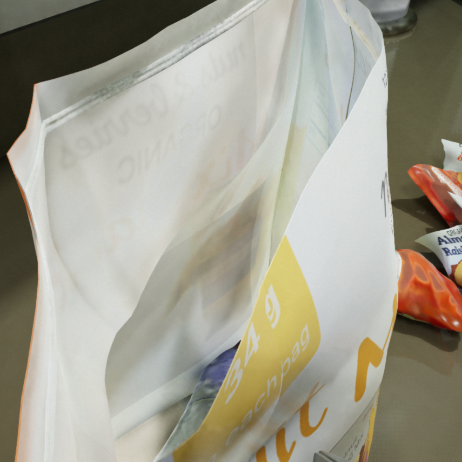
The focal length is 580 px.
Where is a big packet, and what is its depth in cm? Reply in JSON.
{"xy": [241, 153], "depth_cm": 23.3}
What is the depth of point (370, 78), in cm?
13.8
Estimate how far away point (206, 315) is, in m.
0.332
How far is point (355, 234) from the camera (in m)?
0.129
